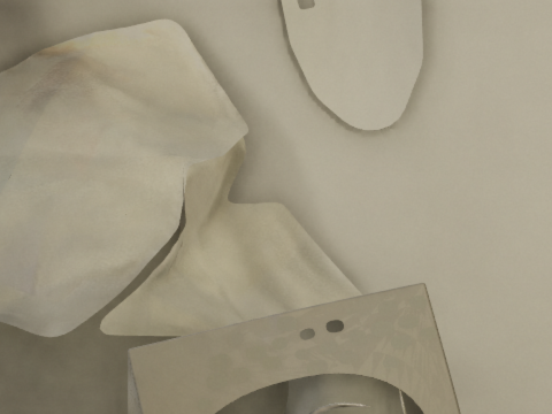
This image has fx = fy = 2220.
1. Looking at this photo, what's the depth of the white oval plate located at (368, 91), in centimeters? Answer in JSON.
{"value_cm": 94.9}
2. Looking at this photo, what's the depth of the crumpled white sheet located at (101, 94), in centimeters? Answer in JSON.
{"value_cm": 91.2}
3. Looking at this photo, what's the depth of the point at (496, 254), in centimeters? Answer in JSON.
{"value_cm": 93.6}
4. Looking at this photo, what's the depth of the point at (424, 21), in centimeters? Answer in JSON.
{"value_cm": 96.2}
